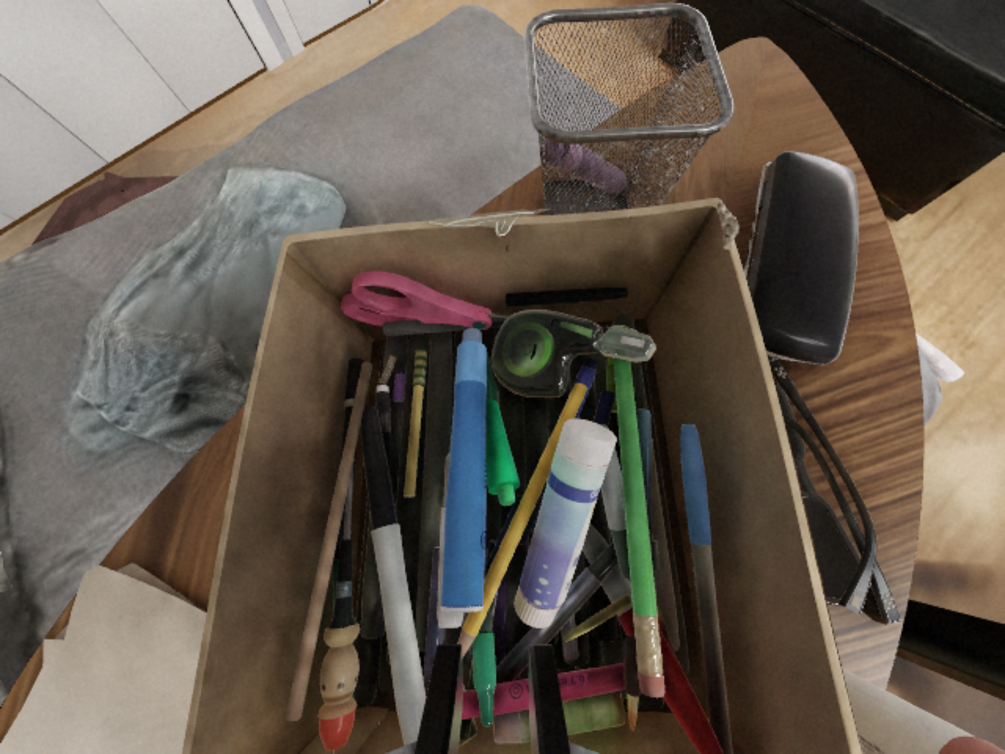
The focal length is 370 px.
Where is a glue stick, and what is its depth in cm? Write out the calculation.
Position in the image: (545, 569)
Edge pixels: (534, 533), (582, 548)
Apparent span = √((582 - 534)² + (548 - 533)²) = 50 px
Physical span ≈ 2.1 cm
Depth = focal length × physical span / apparent span = 370 × 2.1 / 50 = 15.5 cm
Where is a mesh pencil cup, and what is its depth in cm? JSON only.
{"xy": [586, 14], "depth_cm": 20.9}
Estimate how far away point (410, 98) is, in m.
0.94
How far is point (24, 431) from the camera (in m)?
0.70
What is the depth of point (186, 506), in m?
0.24
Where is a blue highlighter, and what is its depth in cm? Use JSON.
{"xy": [459, 556], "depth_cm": 14.9}
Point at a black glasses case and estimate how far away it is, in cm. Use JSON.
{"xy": [811, 187], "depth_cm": 25.1}
